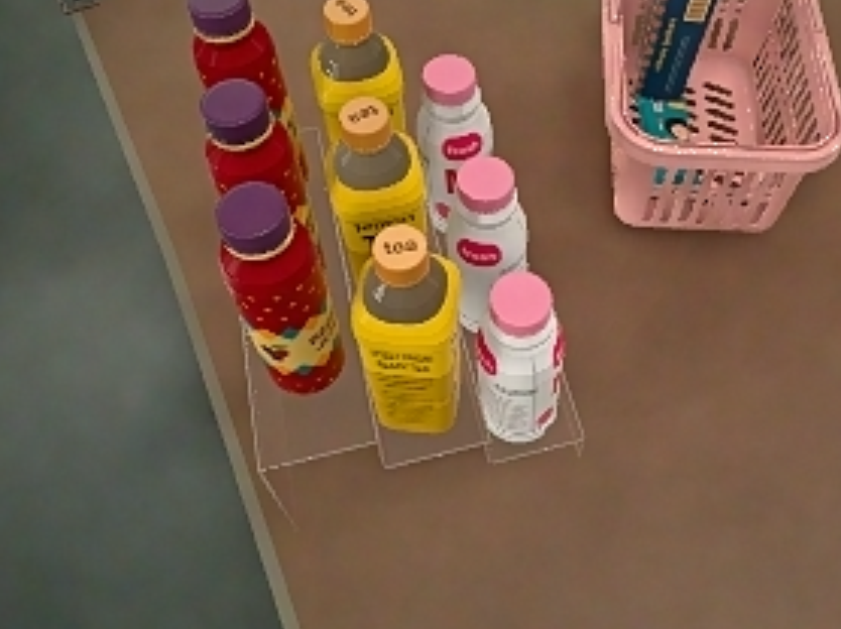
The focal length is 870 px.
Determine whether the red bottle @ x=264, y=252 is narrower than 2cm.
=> No
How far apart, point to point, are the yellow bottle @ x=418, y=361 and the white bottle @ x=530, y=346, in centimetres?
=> About 7.3cm
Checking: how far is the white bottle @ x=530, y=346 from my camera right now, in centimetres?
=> About 55.3cm
